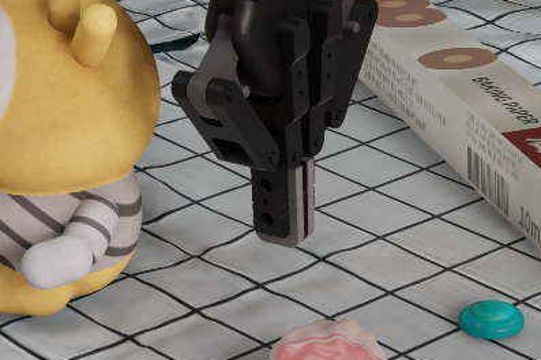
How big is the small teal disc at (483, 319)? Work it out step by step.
True size ≈ 3.0 cm
Edges: (457, 319), (524, 319)
Apparent size = 524 - 457 = 67 px
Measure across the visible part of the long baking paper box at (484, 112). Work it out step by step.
True size ≈ 5.8 cm
Edges: (446, 160), (517, 73)
Apparent size = √((517 - 446)² + (160 - 73)²) = 112 px
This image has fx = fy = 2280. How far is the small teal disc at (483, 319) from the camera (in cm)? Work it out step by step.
Depth = focal length × true size / apparent size = 2280 × 3.0 / 67 = 102.1 cm
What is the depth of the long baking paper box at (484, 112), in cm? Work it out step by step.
Depth = focal length × true size / apparent size = 2280 × 5.8 / 112 = 118.1 cm
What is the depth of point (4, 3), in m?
0.968
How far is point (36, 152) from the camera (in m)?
0.960
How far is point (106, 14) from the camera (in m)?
0.931
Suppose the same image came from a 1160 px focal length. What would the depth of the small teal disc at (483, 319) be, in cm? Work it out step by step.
Depth = focal length × true size / apparent size = 1160 × 3.0 / 67 = 51.9 cm
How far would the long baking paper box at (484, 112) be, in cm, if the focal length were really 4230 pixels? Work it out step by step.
Depth = focal length × true size / apparent size = 4230 × 5.8 / 112 = 219.1 cm
